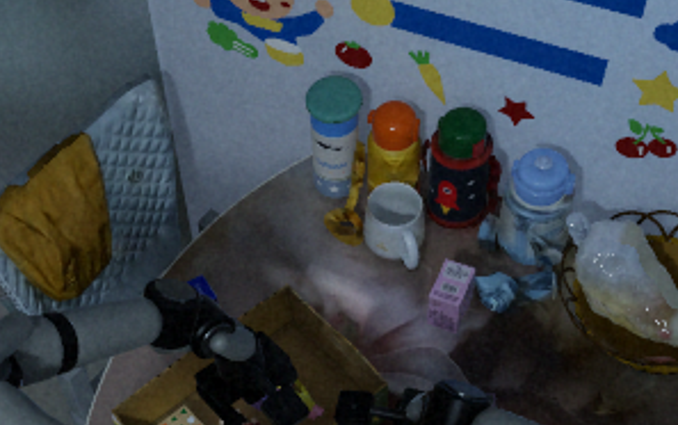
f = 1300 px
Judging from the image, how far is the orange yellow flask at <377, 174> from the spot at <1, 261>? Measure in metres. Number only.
0.56
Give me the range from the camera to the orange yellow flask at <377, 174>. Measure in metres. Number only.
1.91
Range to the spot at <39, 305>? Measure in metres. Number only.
1.91
